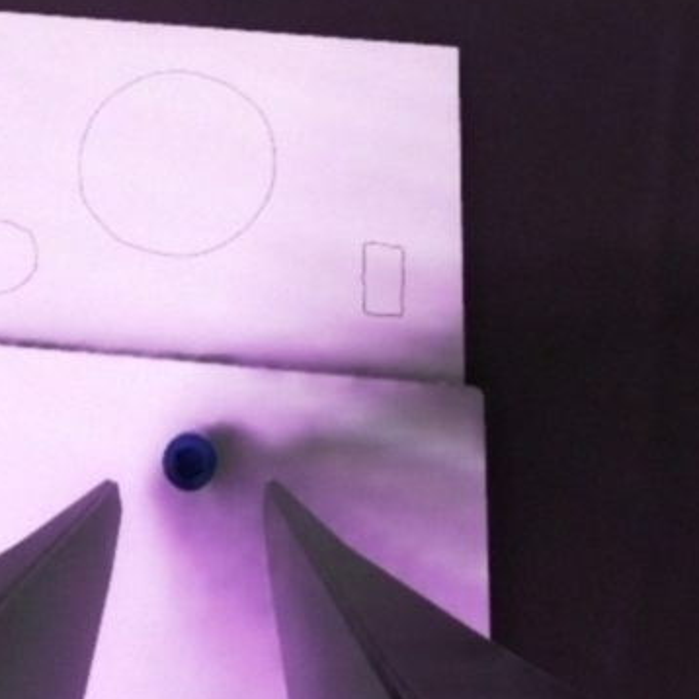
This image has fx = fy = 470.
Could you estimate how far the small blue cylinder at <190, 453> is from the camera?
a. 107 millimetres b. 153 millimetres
a. 107 millimetres
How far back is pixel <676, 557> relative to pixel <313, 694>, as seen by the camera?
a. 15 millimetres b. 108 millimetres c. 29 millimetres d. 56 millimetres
b. 108 millimetres
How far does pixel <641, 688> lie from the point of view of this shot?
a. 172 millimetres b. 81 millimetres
a. 172 millimetres
